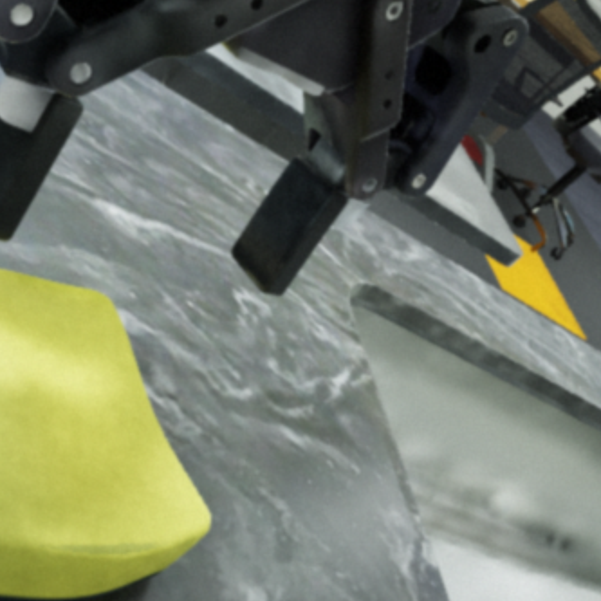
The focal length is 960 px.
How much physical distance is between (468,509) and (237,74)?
14.18 inches

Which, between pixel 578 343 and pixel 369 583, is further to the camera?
pixel 578 343

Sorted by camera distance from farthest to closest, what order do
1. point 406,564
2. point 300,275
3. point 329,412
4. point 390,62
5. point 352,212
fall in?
point 300,275, point 329,412, point 406,564, point 352,212, point 390,62

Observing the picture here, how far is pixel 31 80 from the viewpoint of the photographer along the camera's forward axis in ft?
0.649

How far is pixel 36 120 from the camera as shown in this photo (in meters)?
0.203

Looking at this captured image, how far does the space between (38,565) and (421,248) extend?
1.469ft

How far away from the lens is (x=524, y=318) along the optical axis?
0.695m

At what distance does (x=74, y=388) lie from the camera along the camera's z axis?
268mm

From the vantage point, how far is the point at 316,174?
0.275m

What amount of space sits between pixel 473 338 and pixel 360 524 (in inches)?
9.71

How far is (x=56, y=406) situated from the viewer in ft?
0.842

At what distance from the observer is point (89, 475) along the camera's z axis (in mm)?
251

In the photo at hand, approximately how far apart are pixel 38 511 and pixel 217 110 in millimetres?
567

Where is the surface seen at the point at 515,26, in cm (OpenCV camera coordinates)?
(5.8, -7.4, 26.1)

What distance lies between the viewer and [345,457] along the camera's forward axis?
15.81 inches

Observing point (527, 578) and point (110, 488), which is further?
point (527, 578)

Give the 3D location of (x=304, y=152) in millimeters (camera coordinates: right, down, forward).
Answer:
(3, -126, 821)
